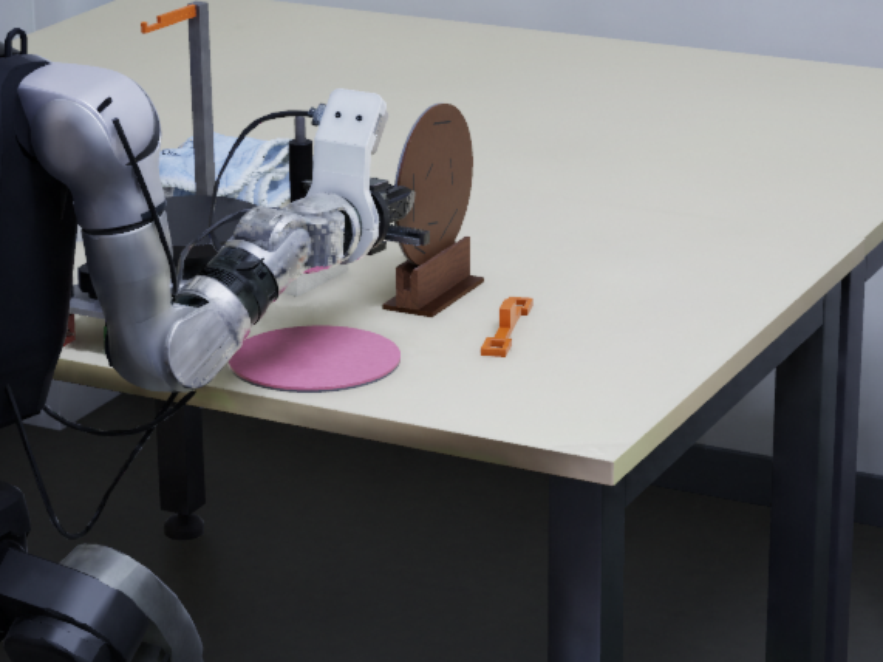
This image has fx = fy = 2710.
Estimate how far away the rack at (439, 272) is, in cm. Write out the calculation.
Actual size: about 4.5 cm
Edges: (422, 264), (441, 310)
Size in the image = sqrt((441 - 422)^2 + (310 - 264)^2) = 50 px
Depth = focal length * actual size / size in the image = 2710 * 4.5 / 50 = 243.9 cm
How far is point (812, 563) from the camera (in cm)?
264.1
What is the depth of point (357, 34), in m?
3.335
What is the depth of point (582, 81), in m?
3.116
